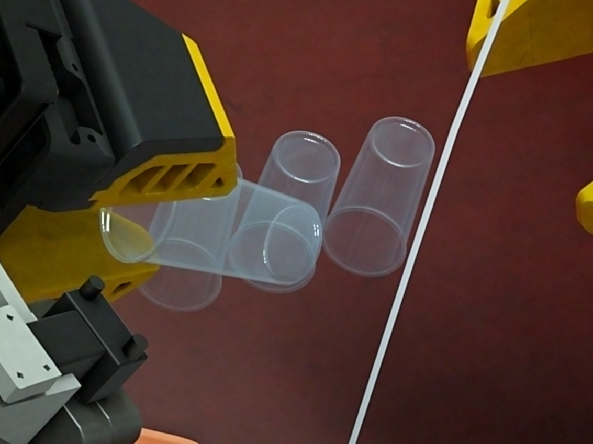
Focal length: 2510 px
Q1. Would the clear cup at (380,167) go between two walls 6 cm apart? (yes/no)
A1. Yes.

